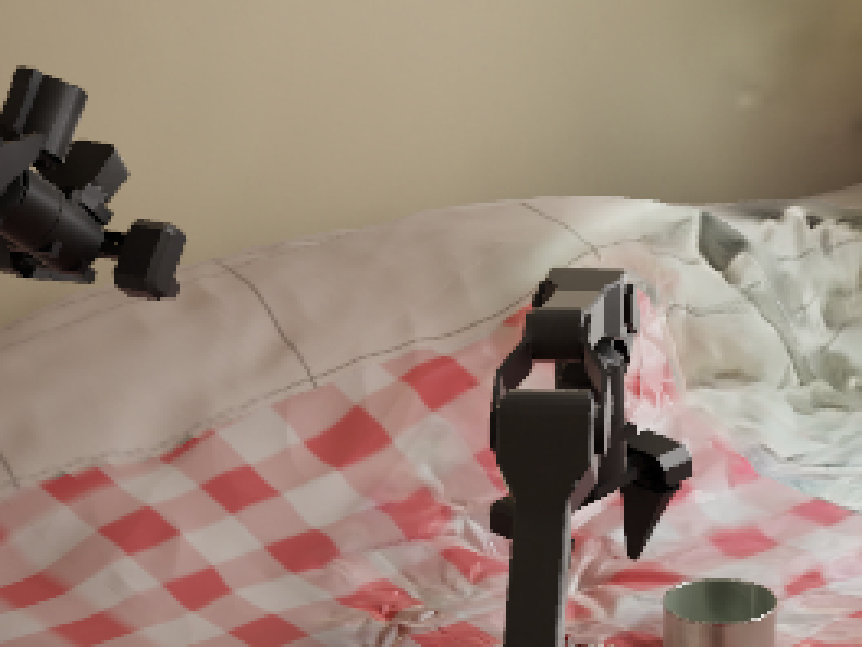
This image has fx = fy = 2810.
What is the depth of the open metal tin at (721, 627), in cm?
239.5
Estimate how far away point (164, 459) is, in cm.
273.6
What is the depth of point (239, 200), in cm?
316.7
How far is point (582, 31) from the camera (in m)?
3.276
